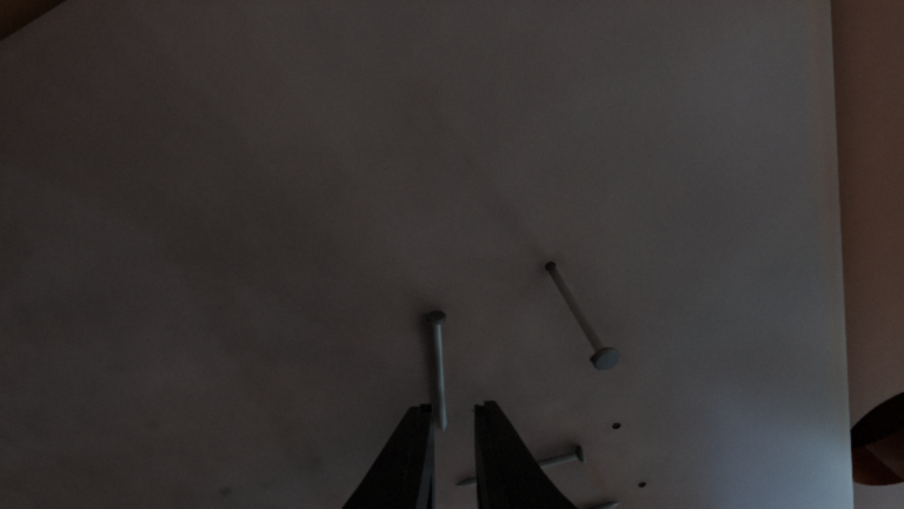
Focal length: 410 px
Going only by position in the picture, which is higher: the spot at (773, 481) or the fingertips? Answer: the fingertips
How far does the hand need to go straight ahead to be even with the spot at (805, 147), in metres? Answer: 0.017 m
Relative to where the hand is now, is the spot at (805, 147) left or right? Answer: right
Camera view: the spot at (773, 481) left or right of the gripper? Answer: right
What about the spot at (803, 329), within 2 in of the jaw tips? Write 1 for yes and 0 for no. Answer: 0
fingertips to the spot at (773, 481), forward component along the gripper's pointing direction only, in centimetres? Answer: 2.0 cm
